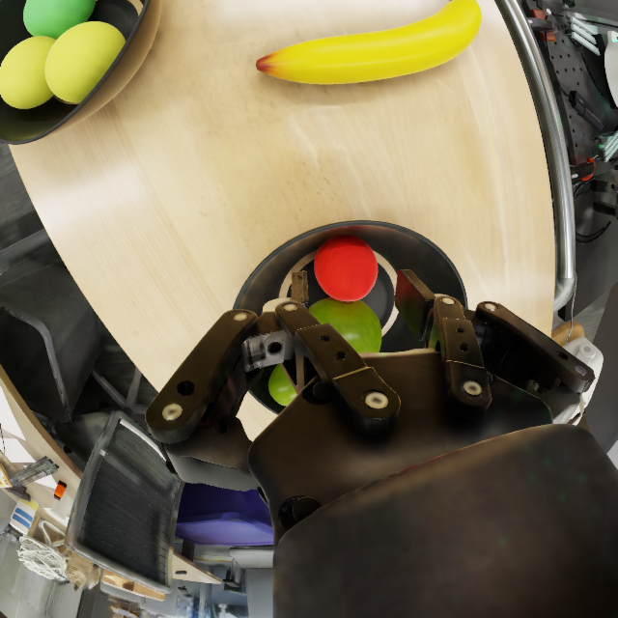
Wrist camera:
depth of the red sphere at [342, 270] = 7 in
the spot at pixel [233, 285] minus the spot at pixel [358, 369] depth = 6 in
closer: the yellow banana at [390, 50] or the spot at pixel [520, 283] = the yellow banana at [390, 50]
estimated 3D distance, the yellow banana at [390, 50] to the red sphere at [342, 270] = 6 in
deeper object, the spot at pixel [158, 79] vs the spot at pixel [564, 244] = the spot at pixel [564, 244]
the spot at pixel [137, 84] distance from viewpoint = 6 in
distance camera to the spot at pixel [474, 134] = 7 in
